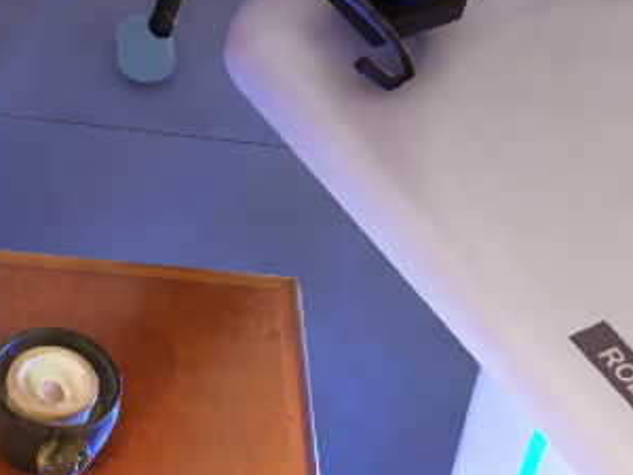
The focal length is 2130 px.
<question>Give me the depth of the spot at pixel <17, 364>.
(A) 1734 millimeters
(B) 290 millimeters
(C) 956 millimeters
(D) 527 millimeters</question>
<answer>(C)</answer>
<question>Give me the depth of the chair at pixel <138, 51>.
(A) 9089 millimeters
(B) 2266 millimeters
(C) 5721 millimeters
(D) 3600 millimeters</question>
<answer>(B)</answer>
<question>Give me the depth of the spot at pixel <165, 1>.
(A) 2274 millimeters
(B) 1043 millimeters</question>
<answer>(A)</answer>
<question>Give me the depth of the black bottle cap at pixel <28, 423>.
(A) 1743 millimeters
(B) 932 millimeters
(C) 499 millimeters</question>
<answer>(B)</answer>
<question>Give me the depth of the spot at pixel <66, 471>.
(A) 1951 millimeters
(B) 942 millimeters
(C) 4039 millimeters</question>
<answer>(B)</answer>
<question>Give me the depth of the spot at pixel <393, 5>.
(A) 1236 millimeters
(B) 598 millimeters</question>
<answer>(A)</answer>
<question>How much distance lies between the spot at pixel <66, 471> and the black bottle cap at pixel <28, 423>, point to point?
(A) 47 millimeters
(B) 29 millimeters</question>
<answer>(B)</answer>
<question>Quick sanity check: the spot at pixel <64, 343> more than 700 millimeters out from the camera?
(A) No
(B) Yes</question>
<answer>(B)</answer>
